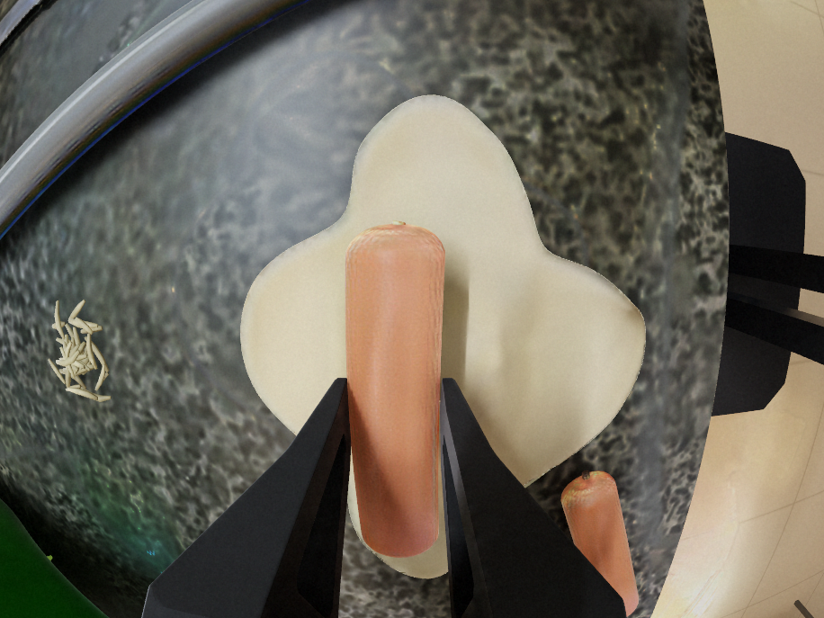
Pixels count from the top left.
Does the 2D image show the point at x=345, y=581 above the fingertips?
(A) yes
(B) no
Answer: B
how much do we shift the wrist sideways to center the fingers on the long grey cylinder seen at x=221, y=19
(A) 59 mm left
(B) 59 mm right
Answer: A
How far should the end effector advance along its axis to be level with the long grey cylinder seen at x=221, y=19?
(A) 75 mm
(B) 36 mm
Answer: A
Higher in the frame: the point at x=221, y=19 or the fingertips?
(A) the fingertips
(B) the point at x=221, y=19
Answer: B
